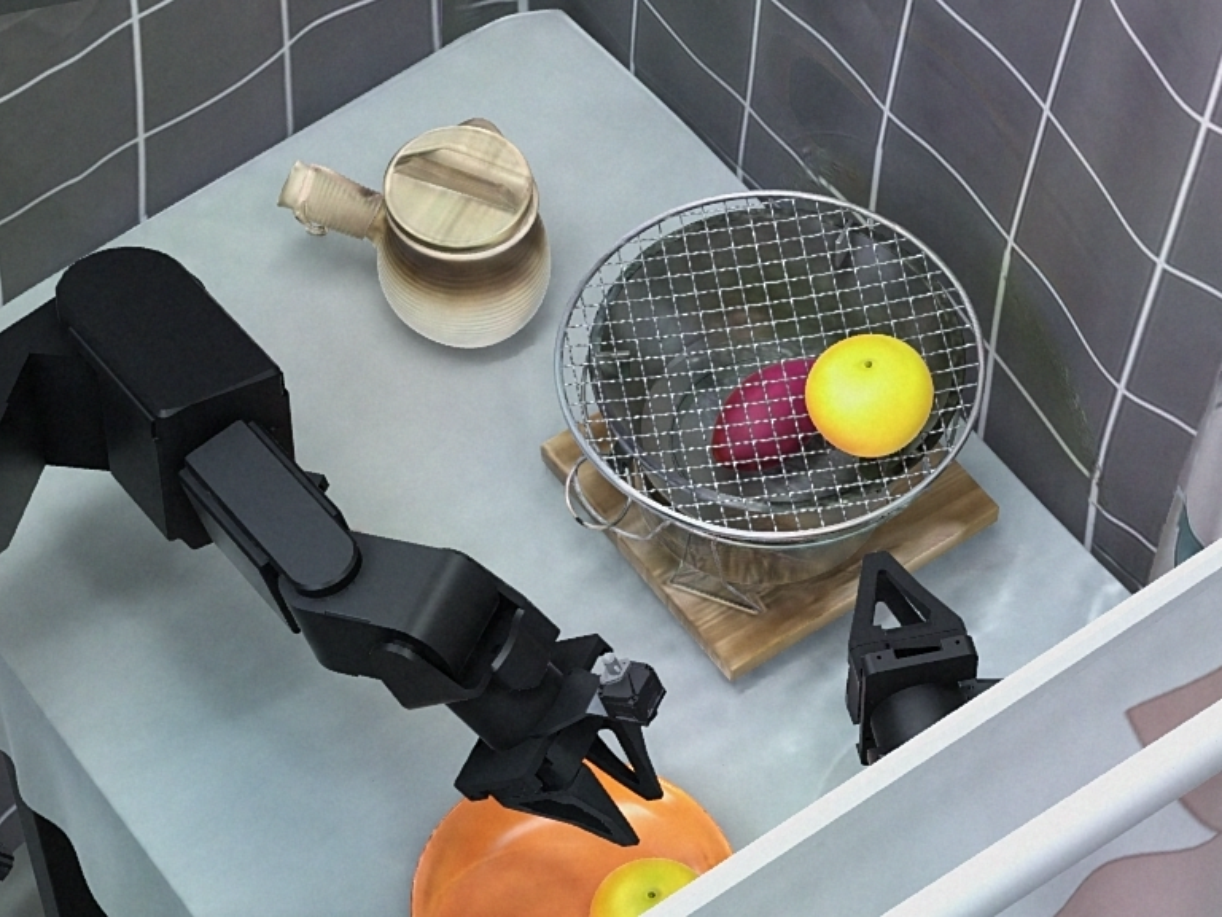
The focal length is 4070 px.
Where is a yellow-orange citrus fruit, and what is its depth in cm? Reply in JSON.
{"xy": [850, 386], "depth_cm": 238.3}
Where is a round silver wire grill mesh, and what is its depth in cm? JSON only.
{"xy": [557, 351], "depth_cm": 247.2}
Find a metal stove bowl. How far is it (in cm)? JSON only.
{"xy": [707, 559], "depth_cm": 252.3}
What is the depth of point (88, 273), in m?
2.409
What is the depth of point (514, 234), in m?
2.710
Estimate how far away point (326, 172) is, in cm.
266.1
